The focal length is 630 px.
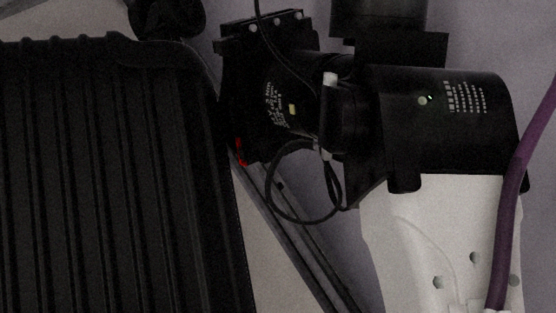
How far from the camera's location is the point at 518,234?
27.5 cm

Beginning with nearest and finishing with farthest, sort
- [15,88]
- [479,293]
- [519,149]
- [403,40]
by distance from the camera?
[479,293] → [519,149] → [403,40] → [15,88]

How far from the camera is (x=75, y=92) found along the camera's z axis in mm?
433

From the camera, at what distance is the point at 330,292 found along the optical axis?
0.67 meters

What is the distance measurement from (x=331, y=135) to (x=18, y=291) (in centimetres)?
22.2

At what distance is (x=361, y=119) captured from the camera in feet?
0.94

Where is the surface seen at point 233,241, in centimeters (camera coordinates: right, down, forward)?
(-3.0, 5.8, 42.8)

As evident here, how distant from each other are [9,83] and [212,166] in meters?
0.15

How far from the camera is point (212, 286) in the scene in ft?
1.34

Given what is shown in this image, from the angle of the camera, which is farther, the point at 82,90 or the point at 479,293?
the point at 82,90

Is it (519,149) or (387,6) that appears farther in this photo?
(387,6)

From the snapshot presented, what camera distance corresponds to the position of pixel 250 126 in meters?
0.43

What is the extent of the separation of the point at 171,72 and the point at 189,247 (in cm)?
12.7

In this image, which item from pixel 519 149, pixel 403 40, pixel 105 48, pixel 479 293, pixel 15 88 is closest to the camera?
pixel 479 293

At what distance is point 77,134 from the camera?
1.392 feet

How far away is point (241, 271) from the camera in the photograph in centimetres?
42.4

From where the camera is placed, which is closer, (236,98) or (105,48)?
(236,98)

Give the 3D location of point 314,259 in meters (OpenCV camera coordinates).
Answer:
(0.039, 0.111, 0.678)

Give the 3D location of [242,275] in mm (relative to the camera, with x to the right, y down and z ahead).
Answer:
(-24, 80, 424)

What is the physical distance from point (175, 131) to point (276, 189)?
31.0 centimetres

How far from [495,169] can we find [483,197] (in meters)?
0.01

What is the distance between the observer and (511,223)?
26.1 centimetres

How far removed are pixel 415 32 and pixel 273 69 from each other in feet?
0.36
